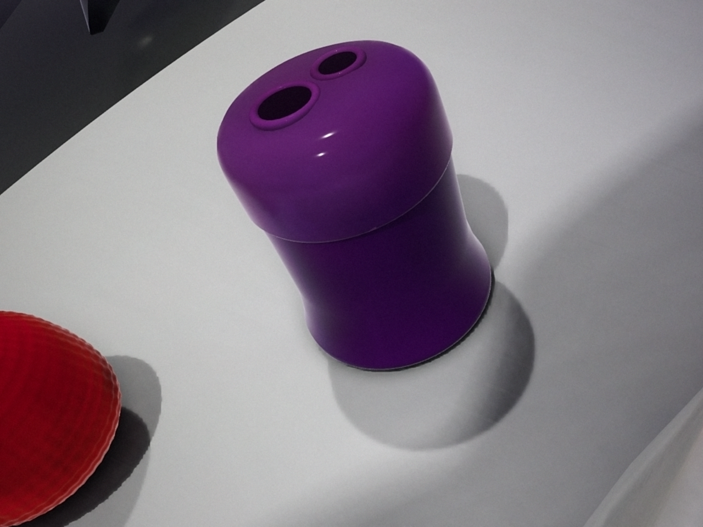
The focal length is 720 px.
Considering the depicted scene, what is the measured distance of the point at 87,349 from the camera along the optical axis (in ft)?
0.528

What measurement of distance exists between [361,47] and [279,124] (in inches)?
1.04

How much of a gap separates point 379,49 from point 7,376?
9.6 centimetres

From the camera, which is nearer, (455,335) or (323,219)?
(323,219)

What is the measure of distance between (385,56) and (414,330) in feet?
0.184

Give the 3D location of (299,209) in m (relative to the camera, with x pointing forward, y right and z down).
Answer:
(0.128, -0.009, -0.010)

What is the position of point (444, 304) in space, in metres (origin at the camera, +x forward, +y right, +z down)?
(0.152, 0.020, 0.009)

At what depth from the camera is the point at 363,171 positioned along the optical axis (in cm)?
12.3

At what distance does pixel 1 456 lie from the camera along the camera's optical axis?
0.139 meters

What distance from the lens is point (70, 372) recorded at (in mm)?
151

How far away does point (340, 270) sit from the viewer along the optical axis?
0.140 metres

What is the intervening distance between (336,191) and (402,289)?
30mm

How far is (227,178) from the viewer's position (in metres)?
0.137

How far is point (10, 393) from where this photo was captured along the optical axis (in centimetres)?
14.0

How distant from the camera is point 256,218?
0.138m

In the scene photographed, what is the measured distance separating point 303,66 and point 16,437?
91mm

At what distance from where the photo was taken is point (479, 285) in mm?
160

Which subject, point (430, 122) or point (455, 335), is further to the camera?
point (455, 335)

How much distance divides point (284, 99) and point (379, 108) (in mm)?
20

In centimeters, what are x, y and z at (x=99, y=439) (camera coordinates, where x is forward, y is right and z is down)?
(15.4, -5.4, 3.7)
